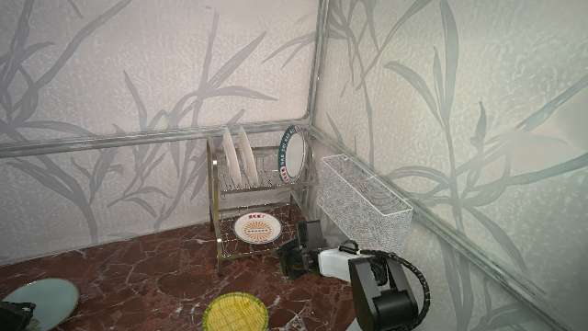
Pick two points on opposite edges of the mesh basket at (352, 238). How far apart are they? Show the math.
Physical span ≈ 19.4 cm
Opposite edges: (342, 231), (380, 182)
Span in the image = √((380 - 342)² + (231 - 182)²) = 62 px
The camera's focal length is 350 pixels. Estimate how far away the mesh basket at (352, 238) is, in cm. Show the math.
Depth = focal length · physical span / span in the image = 350 · 19.4 / 62 = 109.5 cm
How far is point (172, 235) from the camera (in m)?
1.27
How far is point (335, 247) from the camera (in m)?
0.82
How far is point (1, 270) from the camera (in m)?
1.06
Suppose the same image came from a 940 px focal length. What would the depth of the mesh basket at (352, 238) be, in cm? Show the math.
Depth = focal length · physical span / span in the image = 940 · 19.4 / 62 = 294.1 cm
